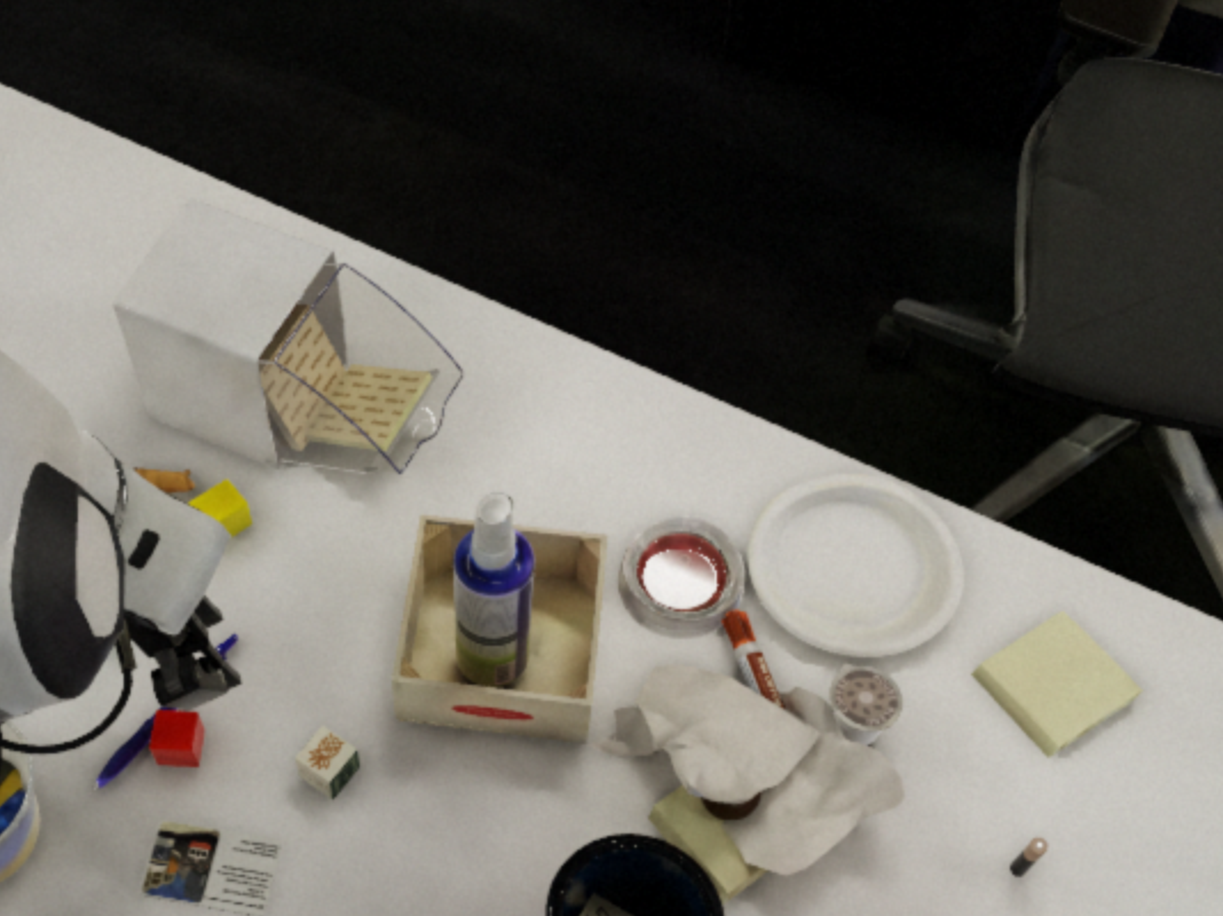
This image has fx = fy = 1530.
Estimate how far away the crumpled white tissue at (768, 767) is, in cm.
100.8
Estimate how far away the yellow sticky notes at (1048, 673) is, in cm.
100.7
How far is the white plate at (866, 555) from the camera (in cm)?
107.5
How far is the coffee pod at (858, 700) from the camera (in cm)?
96.6
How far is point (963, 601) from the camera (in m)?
1.092
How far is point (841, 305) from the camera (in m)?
2.225
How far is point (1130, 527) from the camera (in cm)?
201.3
